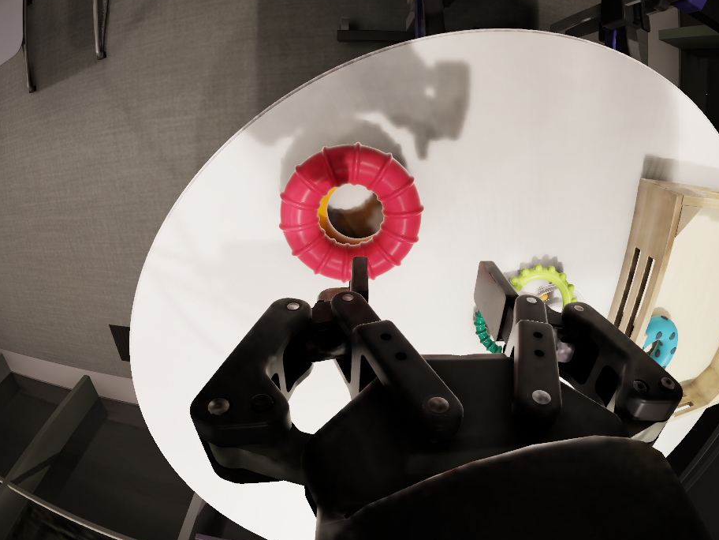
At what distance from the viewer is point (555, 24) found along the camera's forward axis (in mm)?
381

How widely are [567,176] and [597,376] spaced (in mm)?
213

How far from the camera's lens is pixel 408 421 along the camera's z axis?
76mm

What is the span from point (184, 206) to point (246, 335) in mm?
214

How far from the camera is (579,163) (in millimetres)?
257

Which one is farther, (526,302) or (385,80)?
(385,80)

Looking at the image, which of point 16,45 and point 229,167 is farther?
point 16,45

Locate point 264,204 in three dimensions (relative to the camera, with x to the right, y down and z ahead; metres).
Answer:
(-0.073, -0.051, 0.273)

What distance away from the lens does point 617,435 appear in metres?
0.069

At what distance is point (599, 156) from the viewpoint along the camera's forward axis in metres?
0.253

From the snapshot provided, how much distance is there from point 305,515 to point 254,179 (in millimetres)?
507

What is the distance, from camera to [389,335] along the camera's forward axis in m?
0.098

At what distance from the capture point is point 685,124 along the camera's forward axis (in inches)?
9.17

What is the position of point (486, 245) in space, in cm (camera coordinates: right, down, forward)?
(10.4, -2.0, 28.9)

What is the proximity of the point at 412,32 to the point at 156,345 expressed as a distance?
1.142 metres

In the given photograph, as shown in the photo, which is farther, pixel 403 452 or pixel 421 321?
pixel 421 321

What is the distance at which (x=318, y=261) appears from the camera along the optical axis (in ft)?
0.786
